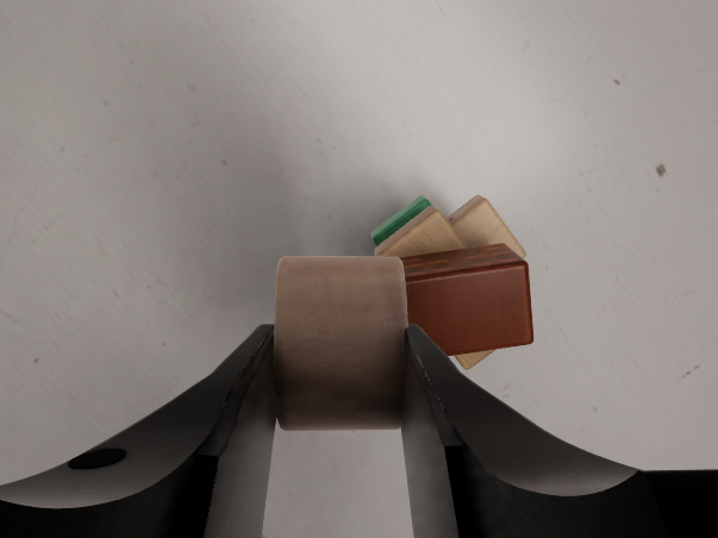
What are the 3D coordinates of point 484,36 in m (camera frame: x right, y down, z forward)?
(0.066, -0.123, 0.316)

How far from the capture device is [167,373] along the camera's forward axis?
1.189 feet

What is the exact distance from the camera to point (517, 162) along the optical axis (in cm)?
33.4

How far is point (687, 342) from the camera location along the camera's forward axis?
0.365 metres

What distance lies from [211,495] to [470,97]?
288 millimetres

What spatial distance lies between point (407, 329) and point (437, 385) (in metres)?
0.032

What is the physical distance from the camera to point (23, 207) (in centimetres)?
33.5

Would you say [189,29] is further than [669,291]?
No

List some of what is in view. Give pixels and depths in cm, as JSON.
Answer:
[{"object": "curved tan wood block", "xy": [344, 355], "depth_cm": 13.0}]

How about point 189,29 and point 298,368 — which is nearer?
point 298,368

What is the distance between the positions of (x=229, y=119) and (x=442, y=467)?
277 millimetres

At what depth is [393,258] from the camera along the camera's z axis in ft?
0.479

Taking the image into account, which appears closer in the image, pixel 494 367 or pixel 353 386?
pixel 353 386

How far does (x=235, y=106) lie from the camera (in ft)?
1.060

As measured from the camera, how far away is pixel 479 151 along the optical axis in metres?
0.332

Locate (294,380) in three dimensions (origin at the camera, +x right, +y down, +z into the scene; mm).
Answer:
(-14, 24, 130)

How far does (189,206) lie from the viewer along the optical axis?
0.337 m

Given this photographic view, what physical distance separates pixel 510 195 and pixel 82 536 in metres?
0.317
